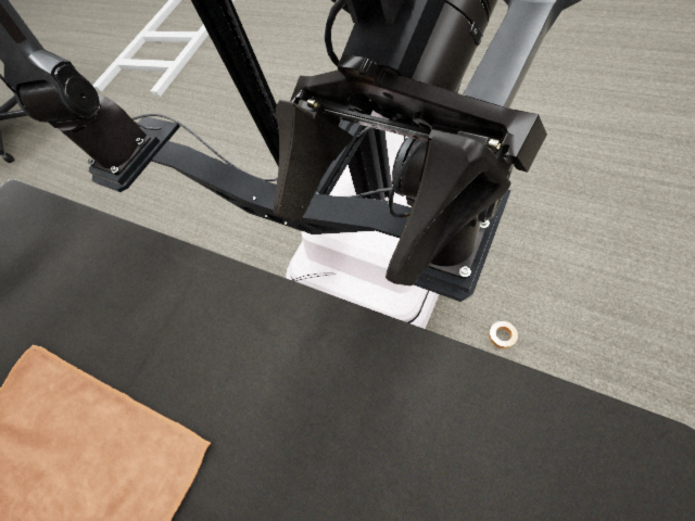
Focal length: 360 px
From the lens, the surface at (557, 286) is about 46 in away.
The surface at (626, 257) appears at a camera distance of 46 in.
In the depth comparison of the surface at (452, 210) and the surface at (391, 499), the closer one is the surface at (452, 210).
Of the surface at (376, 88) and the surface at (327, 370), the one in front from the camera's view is the surface at (376, 88).
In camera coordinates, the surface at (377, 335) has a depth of 17 in.
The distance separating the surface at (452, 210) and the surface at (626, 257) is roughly 52 in.
